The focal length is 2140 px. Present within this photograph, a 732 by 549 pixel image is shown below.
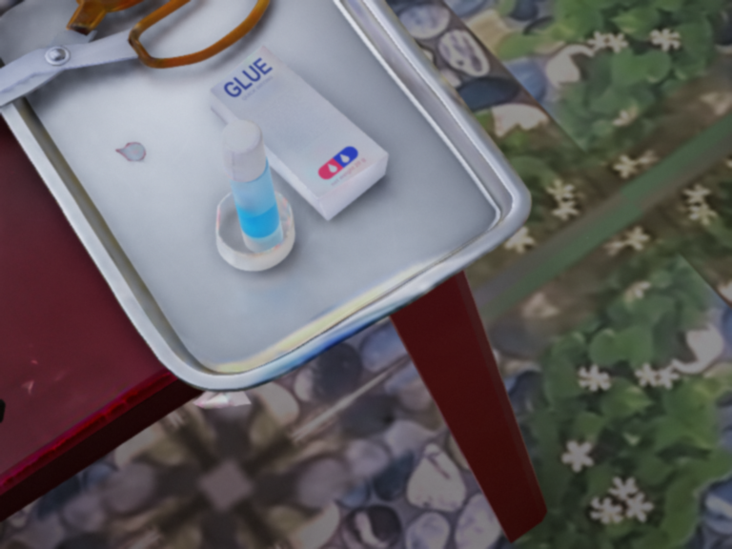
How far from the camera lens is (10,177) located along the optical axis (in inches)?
47.47

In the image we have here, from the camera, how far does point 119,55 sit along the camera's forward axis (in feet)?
4.000

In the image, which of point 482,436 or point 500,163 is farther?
point 482,436

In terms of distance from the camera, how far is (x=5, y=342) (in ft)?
3.800

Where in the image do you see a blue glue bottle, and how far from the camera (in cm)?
(259, 195), 111.6 cm

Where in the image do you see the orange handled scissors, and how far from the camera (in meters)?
[100, 51], 1.220 meters

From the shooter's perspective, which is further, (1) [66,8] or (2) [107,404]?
(1) [66,8]

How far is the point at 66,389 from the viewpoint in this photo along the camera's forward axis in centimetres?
114.4

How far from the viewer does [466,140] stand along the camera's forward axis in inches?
46.61

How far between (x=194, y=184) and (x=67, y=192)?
0.071 metres

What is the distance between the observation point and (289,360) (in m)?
1.124

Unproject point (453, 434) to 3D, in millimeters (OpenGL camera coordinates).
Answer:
(59, -107, -1436)

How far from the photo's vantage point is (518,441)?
4.961 feet

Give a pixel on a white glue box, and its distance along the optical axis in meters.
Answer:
(339, 152), 1.174 meters

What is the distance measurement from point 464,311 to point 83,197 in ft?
0.872

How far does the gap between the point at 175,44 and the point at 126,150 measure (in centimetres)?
7.5

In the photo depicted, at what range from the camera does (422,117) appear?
120.7 centimetres

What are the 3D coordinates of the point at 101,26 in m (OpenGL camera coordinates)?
(-0.154, 0.145, -1.247)

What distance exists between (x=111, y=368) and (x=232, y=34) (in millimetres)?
212
